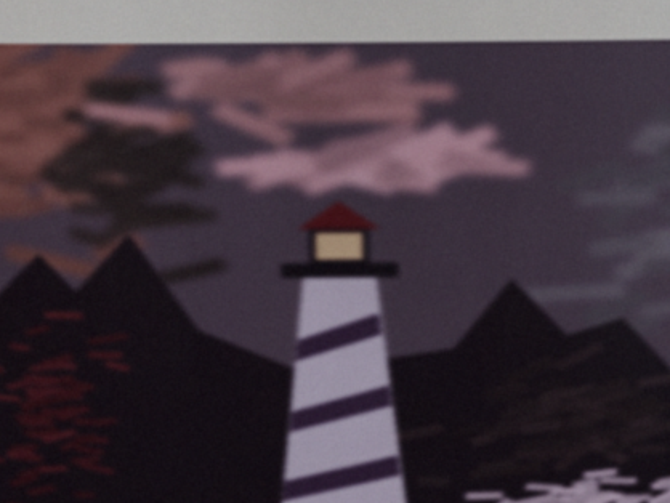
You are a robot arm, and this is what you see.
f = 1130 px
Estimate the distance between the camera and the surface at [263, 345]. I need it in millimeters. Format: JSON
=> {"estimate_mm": 63}
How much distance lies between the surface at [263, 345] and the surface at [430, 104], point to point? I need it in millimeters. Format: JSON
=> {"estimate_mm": 16}
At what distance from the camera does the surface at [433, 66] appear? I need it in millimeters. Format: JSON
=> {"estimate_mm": 59}
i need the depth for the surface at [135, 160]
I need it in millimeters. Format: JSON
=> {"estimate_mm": 61}
